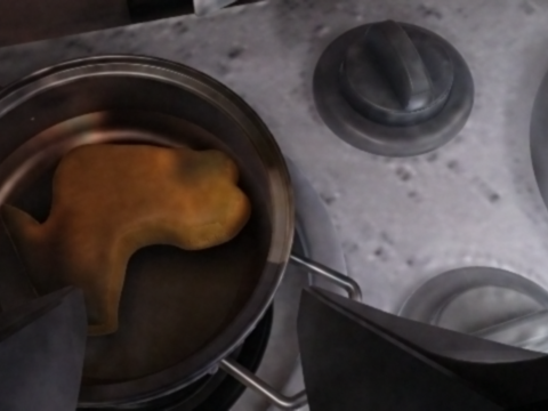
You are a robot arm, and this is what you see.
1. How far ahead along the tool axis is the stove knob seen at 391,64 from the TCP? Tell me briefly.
113 millimetres from the fingertips.
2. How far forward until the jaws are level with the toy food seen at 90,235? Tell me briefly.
Something like 47 millimetres.
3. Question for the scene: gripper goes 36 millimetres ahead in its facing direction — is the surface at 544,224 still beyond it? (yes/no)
yes
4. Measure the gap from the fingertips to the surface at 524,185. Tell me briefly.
143 millimetres, roughly.
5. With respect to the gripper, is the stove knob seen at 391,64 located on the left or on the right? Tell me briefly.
The stove knob seen at 391,64? right.
